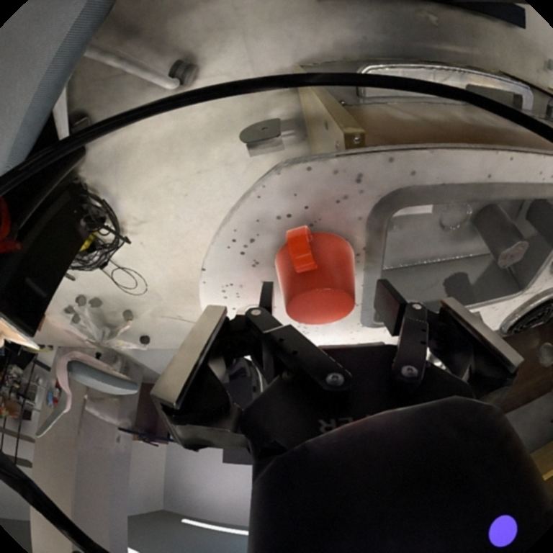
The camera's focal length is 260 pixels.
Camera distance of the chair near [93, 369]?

1105 mm from the camera.

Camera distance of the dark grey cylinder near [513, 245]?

176 mm from the camera.

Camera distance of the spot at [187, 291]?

1201 mm from the camera.

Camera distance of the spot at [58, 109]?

366 mm from the camera.

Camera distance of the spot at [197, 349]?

87 mm from the camera.

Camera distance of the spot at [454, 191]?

131 mm from the camera.

